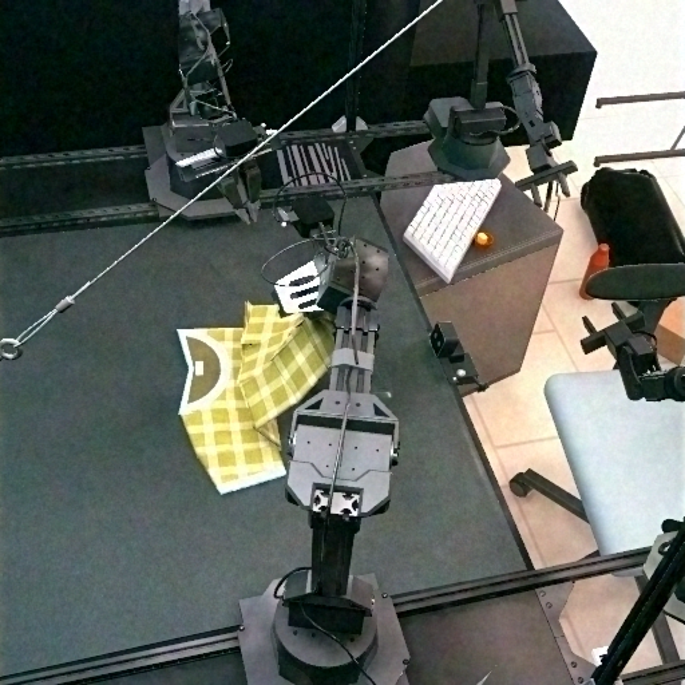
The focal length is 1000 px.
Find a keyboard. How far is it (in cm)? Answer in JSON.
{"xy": [446, 212], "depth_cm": 225.6}
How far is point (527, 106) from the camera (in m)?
1.649
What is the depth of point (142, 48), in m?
1.832
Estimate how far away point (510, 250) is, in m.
2.221
